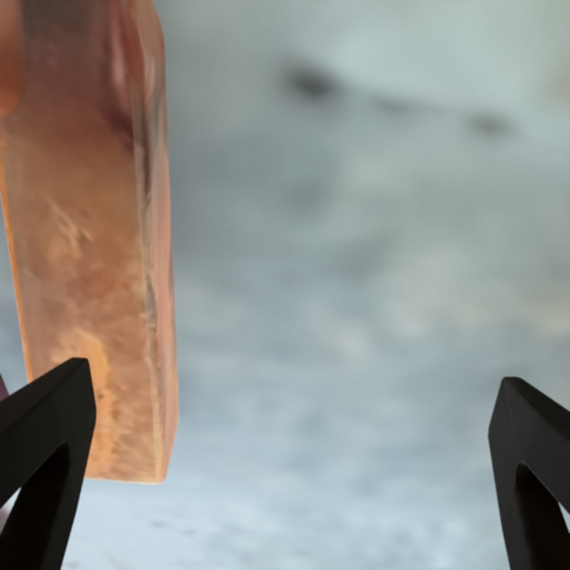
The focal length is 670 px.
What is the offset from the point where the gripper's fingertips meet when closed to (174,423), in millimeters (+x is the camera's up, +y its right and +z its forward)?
(-32, -43, 129)

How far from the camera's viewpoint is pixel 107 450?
8.96 inches

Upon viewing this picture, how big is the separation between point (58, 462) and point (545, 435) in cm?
7.5

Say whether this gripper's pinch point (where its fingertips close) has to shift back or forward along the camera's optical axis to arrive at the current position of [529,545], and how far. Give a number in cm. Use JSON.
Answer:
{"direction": "back", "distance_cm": 1.8}

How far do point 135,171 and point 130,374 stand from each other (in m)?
0.071

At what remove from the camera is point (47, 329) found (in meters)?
0.192

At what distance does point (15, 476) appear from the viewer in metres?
0.087

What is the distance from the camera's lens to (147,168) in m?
0.159

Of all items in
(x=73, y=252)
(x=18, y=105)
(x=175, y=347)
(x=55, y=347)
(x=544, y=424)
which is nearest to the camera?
(x=544, y=424)

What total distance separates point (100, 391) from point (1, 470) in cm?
12.8

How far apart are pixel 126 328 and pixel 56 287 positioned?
22 millimetres

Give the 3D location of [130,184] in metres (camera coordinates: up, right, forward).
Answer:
(0.024, -0.037, 0.160)

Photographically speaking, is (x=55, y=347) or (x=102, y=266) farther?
(x=55, y=347)

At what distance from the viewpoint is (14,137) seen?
0.153 meters

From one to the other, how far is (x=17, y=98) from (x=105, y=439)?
120 millimetres

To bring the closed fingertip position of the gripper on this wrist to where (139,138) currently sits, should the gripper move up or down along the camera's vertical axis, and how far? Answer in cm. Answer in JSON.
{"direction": "up", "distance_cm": 5.3}

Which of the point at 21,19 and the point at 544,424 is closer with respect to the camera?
the point at 544,424

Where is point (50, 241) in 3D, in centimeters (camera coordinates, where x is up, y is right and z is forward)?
(1.1, -6.0, 17.2)

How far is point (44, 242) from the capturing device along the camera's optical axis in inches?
6.78

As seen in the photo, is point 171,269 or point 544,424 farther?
point 171,269

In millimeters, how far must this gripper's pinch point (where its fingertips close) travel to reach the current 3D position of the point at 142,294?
77

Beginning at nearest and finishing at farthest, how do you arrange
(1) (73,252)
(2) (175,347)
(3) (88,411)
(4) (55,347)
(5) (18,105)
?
(3) (88,411)
(5) (18,105)
(1) (73,252)
(4) (55,347)
(2) (175,347)

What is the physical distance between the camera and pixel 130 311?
0.186 metres

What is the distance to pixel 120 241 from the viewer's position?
171mm

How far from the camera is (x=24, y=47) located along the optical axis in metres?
0.140

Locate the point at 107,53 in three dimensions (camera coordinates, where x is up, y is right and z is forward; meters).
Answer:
(0.048, -0.037, 0.139)
